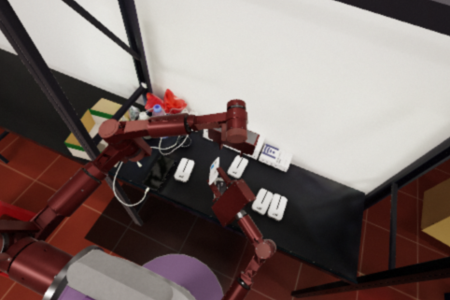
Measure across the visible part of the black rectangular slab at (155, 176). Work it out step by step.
Physical size ≈ 17.6 cm
Edge pixels: (147, 191), (168, 157)
Apparent size = √((168 - 147)² + (191 - 157)²) = 40 px
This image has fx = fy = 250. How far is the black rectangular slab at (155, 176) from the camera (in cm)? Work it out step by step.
Distance from the camera = focal length · physical size / apparent size = 250 · 17.6 / 40 = 110.0 cm
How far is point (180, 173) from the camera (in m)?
1.112
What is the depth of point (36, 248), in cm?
59.4
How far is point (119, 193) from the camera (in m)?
1.301
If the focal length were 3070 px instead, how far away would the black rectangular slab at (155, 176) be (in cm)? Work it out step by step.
Distance from the camera = focal length · physical size / apparent size = 3070 · 17.6 / 40 = 1350.8 cm
